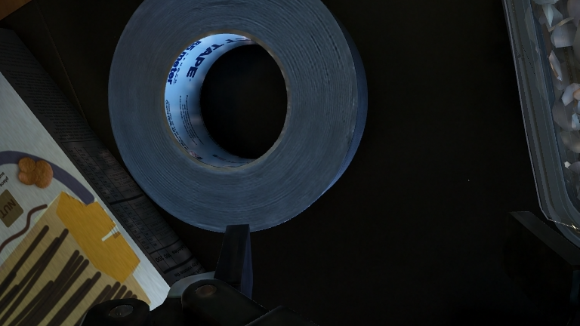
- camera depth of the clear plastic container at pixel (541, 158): 8.4 in
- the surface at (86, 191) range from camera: 12.1 in
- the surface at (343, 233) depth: 12.3 in
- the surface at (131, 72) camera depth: 11.2 in
